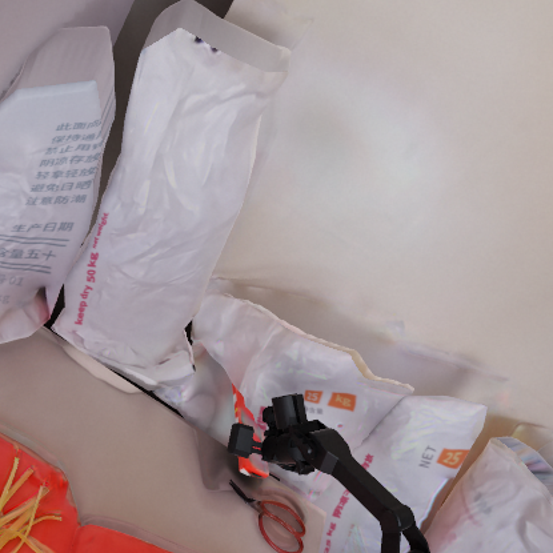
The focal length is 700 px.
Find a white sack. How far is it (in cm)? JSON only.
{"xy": [183, 132], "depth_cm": 119.5}
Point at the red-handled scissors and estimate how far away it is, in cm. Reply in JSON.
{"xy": [267, 513], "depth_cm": 141.5}
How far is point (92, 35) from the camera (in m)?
1.091
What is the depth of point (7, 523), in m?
1.141
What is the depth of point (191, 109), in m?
1.198
